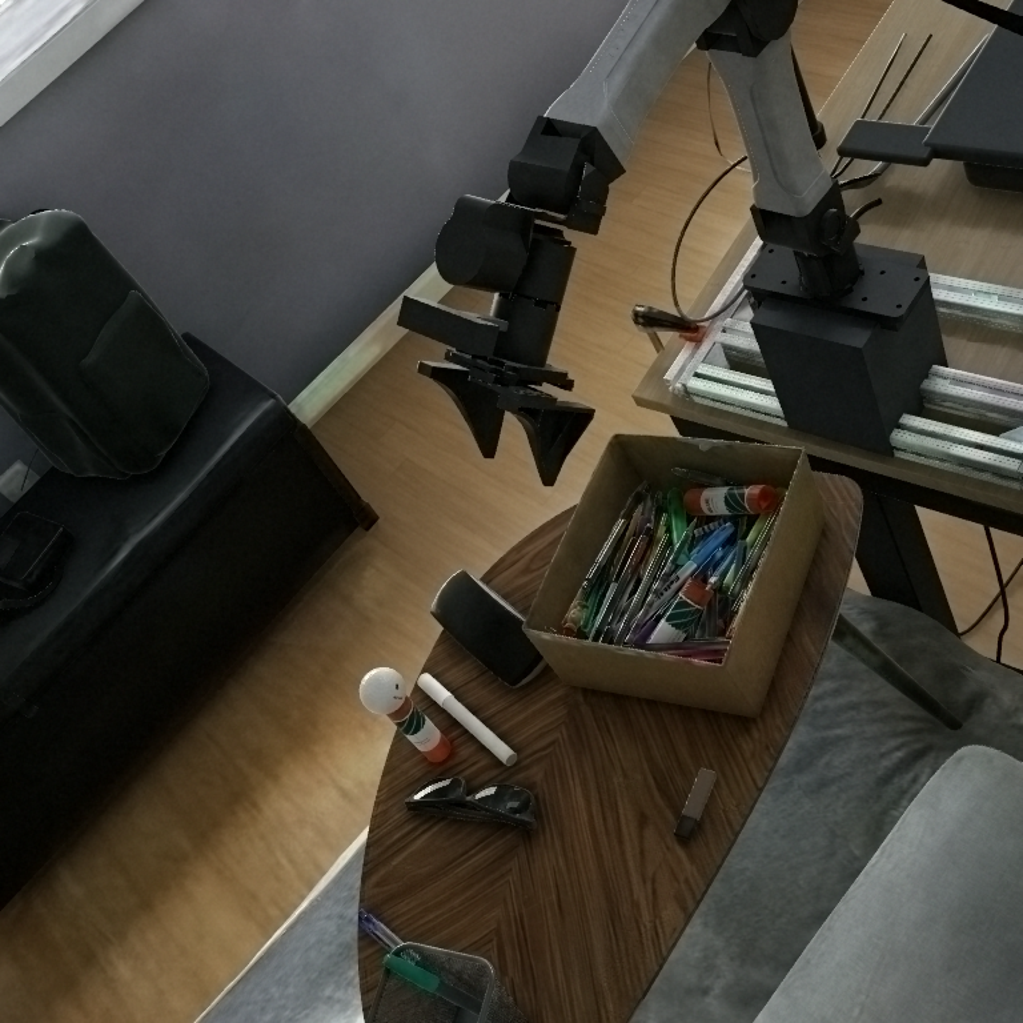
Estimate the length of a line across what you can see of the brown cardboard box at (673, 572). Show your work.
Physical span ≈ 25.5 cm
Endpoints: (632, 696), (719, 439)
Span in pixels = sqrt((719 - 632)^2 + (696 - 439)^2) = 271 px
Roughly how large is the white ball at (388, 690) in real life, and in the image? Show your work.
Physical span ≈ 4.2 cm
Endpoints: (359, 690), (406, 690)
Span in pixels = 406 - 359 = 47 px
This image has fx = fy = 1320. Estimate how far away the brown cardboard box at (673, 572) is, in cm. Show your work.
Distance from the camera = focal length * physical span / span in pixels = 1320 * 25.5 / 271 = 124.2 cm
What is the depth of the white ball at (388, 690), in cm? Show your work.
Distance from the camera = focal length * physical span / span in pixels = 1320 * 4.2 / 47 = 118.0 cm
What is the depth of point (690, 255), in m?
2.98
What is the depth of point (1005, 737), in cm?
160.1
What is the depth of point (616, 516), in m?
1.32
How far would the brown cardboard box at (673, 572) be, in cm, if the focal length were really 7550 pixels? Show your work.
Distance from the camera = focal length * physical span / span in pixels = 7550 * 25.5 / 271 = 710.4 cm
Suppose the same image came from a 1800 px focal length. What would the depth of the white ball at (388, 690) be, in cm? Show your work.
Distance from the camera = focal length * physical span / span in pixels = 1800 * 4.2 / 47 = 160.9 cm
